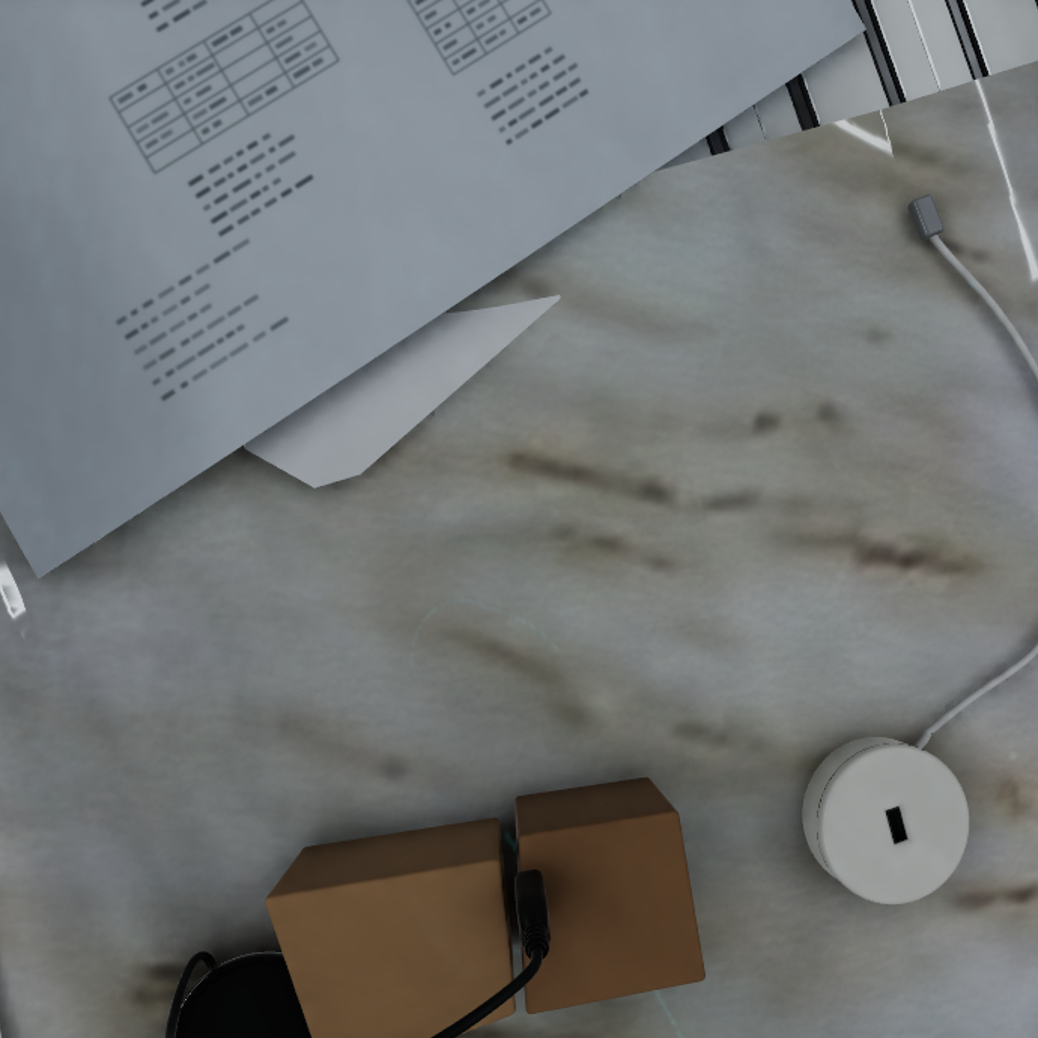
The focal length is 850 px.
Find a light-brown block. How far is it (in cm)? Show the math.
Position in the image: (596, 853)
Endpoints: (582, 786), (616, 997)
Span in the image = sqrt((616 - 582)**2 + (997 - 786)**2) = 214 px
Actual span ~ 7.1 cm
Distance = focal length * actual span / span in the image = 850 * 7.1 / 214 = 28.2 cm
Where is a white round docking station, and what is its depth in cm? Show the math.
Position in the image: (867, 829)
Endpoints: (809, 781), (961, 857)
Span in the image = sqrt((961 - 809)**2 + (857 - 781)**2) = 170 px
Actual span ~ 6.2 cm
Distance = focal length * actual span / span in the image = 850 * 6.2 / 170 = 31.0 cm
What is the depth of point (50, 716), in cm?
29.7
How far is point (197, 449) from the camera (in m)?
0.29
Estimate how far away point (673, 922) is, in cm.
27.4
